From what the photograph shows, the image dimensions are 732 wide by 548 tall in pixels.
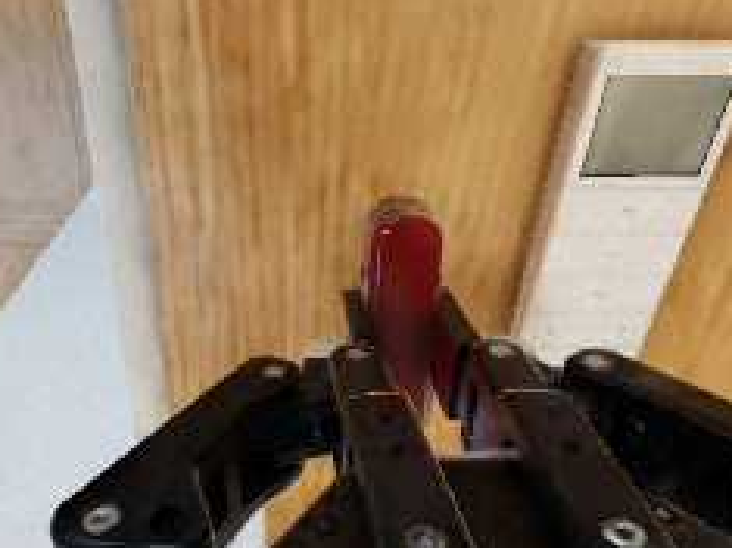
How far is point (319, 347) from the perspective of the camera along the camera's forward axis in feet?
0.45

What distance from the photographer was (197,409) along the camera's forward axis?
0.10 m

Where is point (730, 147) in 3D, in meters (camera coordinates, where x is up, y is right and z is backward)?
(0.034, 0.106, -0.199)

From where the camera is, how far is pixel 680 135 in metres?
0.18

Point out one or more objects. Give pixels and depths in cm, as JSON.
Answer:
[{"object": "white remote control", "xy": [621, 228], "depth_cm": 18.8}]

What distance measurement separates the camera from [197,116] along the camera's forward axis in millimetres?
167

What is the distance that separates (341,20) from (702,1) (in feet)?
0.32

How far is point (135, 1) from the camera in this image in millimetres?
152

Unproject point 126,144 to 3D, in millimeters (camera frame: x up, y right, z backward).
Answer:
(36, -74, -171)

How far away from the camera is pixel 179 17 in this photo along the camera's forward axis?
156mm

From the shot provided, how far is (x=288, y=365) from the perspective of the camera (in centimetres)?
11.9

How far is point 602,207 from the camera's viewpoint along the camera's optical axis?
0.18m
